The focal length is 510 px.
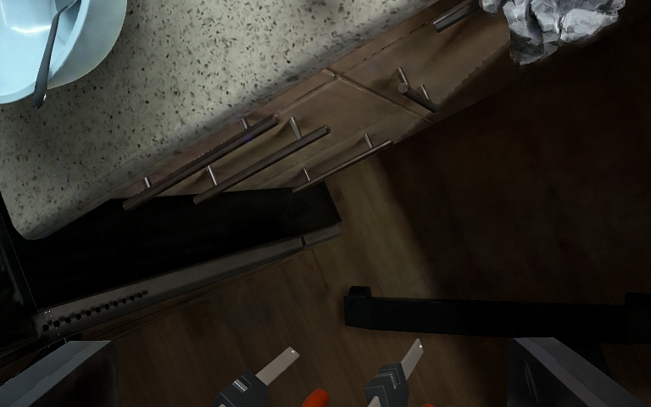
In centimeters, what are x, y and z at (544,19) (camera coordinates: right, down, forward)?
(16.2, -13.6, 37.5)

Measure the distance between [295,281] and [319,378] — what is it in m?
0.263

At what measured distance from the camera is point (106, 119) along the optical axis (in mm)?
439

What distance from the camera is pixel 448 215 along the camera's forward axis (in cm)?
118.5

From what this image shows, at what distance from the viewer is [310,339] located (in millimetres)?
1337

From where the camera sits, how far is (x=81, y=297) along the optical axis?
529 millimetres

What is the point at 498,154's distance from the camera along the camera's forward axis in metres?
1.136

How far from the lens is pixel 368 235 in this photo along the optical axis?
126.0 centimetres

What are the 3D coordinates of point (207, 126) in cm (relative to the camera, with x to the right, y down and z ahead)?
(-9.5, -6.1, 40.7)

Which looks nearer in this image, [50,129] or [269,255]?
[50,129]

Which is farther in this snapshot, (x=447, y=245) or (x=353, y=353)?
(x=353, y=353)

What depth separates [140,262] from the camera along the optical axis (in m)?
0.615

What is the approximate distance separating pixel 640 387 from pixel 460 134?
2.146 feet

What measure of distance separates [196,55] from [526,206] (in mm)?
912

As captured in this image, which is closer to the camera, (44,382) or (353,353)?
(44,382)

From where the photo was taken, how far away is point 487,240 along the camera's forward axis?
1157 millimetres

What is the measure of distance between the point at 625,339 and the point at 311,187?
72.1cm
